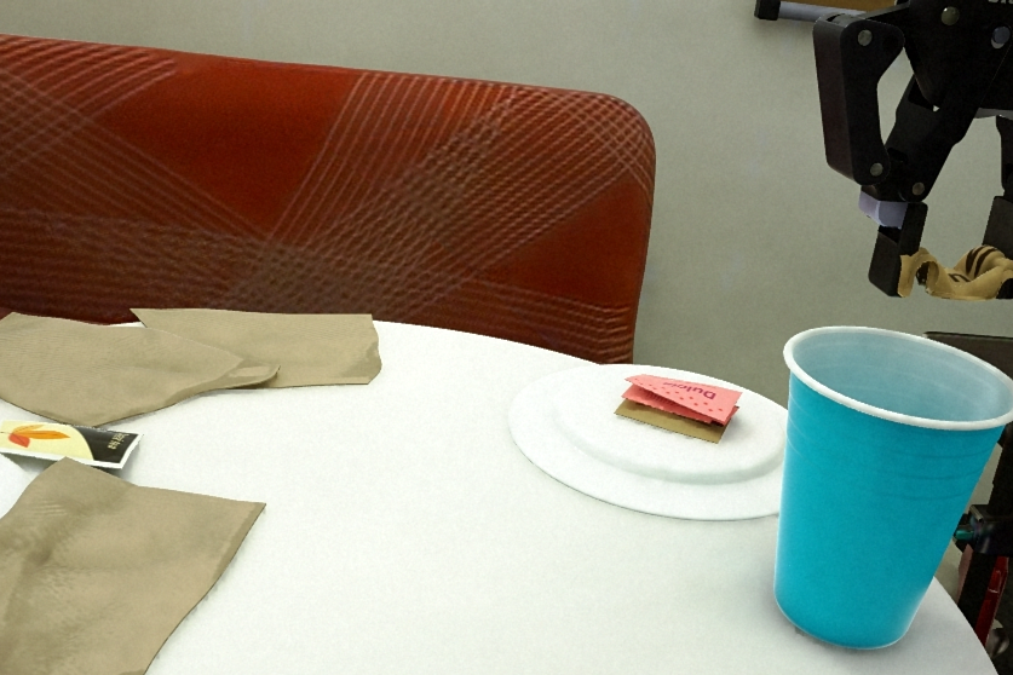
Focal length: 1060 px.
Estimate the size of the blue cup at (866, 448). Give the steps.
Actual size ≈ 13.7 cm
Opposite edges: (781, 610), (924, 338)
Size in the image = √((924 - 781)² + (610 - 338)²) = 307 px
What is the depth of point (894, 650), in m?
0.457
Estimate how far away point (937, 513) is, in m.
0.417
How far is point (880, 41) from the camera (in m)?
0.364
